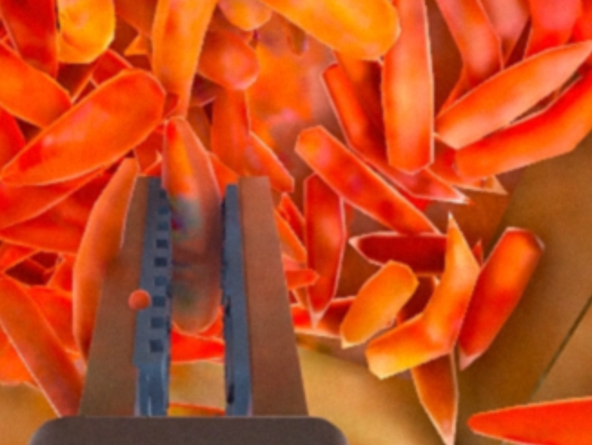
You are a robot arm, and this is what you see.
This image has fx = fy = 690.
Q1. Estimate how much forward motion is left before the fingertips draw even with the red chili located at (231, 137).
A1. Roughly 1.1 inches.

